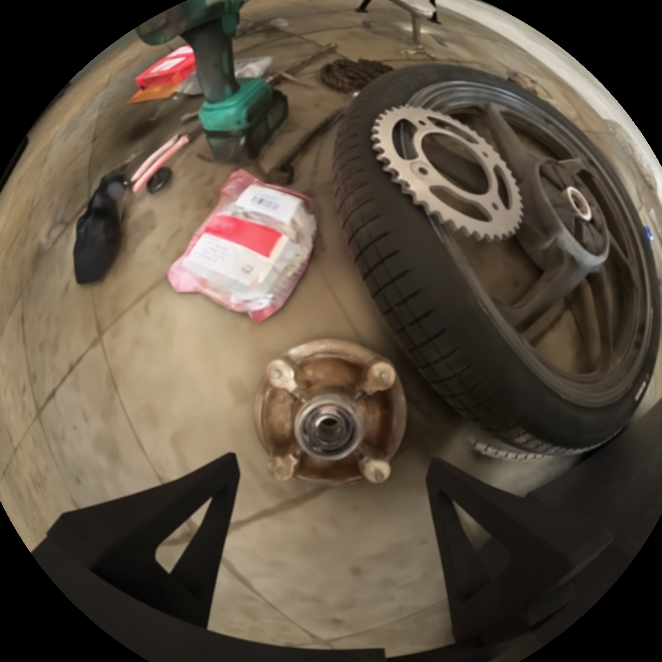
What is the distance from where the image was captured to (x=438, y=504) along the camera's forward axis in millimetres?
78

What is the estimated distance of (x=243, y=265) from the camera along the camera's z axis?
9.01 inches

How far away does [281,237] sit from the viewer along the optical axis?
0.761ft

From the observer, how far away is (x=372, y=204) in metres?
0.17

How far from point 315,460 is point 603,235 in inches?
17.89

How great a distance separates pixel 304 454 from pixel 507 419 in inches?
6.63

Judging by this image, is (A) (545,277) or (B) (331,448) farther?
(A) (545,277)

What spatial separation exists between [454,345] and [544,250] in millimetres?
205

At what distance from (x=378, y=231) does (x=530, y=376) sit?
161mm

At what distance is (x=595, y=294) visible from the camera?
0.21 m

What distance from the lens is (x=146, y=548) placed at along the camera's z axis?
1.26 inches

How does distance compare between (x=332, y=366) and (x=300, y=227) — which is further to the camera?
(x=300, y=227)

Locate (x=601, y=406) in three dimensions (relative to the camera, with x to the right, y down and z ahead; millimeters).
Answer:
(289, 76, 152)

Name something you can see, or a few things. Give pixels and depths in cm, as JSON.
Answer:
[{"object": "large sprocket", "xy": [407, 171], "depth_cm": 16.5}, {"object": "black rag", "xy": [100, 212], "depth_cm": 22.6}, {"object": "pink handled pliers", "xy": [182, 138], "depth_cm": 25.6}, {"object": "motorcycle wheel", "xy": [417, 290], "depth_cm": 16.3}, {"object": "green cordless drill", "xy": [238, 106], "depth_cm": 18.5}]

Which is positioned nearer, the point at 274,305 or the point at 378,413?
the point at 378,413

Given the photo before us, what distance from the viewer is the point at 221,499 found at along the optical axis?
7.8 cm

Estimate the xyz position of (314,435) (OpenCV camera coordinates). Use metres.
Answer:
(-0.012, 0.074, 0.170)

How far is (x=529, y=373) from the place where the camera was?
0.15 m
